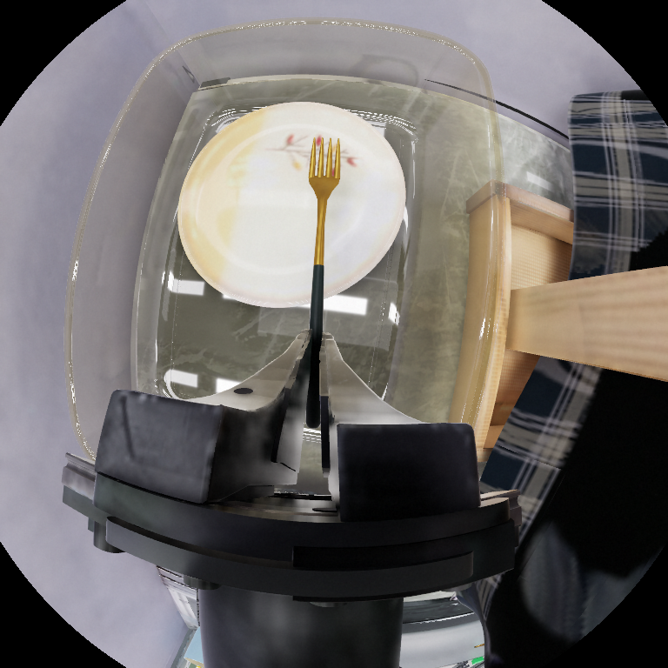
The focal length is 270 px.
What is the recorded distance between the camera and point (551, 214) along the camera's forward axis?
0.551ft

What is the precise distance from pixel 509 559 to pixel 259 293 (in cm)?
21.9

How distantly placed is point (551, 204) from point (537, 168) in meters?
0.106

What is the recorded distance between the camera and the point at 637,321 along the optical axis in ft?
0.212

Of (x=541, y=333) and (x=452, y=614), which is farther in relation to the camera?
(x=452, y=614)

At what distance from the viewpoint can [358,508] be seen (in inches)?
1.03

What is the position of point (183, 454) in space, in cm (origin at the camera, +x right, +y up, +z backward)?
(-1.9, -1.5, -2.8)

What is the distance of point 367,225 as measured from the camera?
0.692 feet

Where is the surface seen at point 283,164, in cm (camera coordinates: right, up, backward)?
(-4.6, 15.4, -21.0)

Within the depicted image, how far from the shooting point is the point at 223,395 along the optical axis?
2.55 inches

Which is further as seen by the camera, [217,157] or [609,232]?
[217,157]

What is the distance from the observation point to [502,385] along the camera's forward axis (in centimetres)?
22.8

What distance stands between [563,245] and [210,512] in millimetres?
350

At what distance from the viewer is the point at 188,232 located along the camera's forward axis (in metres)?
0.210

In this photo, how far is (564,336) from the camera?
0.387 ft

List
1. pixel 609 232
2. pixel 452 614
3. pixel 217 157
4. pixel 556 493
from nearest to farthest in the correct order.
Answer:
1. pixel 556 493
2. pixel 609 232
3. pixel 217 157
4. pixel 452 614

